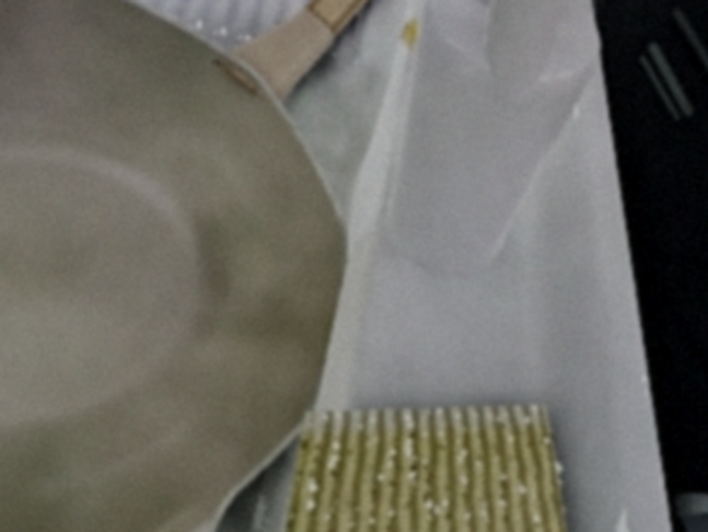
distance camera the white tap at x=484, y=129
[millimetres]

130 millimetres.

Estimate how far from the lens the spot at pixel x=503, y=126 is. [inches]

5.0 inches.

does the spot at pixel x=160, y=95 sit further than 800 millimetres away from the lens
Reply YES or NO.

NO.

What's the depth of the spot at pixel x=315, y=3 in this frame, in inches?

14.3 inches.

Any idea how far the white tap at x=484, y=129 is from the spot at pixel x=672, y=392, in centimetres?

45.7 centimetres.

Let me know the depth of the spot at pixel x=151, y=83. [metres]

0.350 metres.

